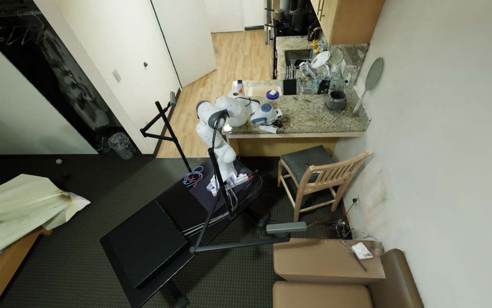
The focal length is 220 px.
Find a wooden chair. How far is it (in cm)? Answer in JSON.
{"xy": [327, 173], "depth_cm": 160.5}
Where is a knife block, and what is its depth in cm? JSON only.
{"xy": [288, 81], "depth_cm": 213.0}
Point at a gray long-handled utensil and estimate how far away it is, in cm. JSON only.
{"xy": [378, 66], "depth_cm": 155.4}
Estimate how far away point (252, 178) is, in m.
1.796
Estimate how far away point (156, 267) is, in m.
1.352
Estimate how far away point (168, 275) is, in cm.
139.8
